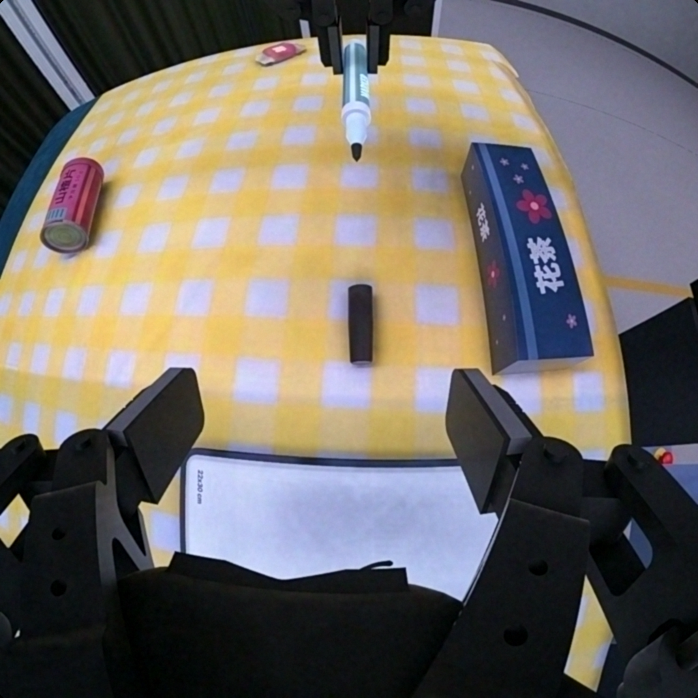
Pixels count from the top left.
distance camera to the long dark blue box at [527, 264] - 0.175 m.
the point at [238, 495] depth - 0.180 m.
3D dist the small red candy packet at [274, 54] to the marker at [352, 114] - 0.296 m.
